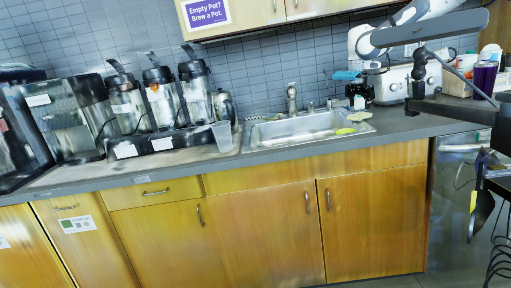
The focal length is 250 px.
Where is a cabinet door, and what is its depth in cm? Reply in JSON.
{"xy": [359, 223], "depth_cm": 112.9}
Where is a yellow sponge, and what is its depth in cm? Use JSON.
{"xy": [355, 117], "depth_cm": 114.5}
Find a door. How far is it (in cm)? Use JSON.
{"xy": [181, 250], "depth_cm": 118.0}
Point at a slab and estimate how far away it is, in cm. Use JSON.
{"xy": [153, 162], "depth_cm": 112.0}
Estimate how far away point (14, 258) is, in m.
1.17
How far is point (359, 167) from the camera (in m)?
1.03
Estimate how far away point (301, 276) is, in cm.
123.6
